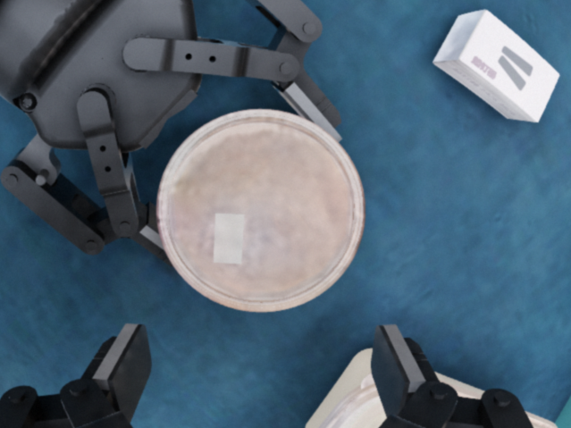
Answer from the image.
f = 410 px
which nearer the small white box at (515, 88) or the spot at pixel (25, 10): the spot at pixel (25, 10)
depth to the spot at pixel (414, 398): 9.8 centimetres
distance the small white box at (515, 88) to the spot at pixel (414, 398): 16.7 centimetres
